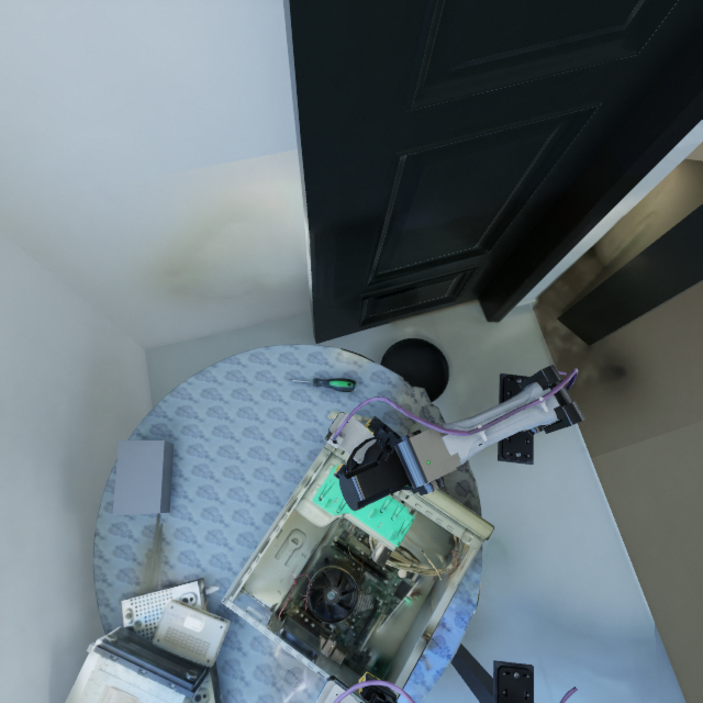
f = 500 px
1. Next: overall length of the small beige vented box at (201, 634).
Best guess, 0.127 m.
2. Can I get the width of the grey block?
0.114 m wide.
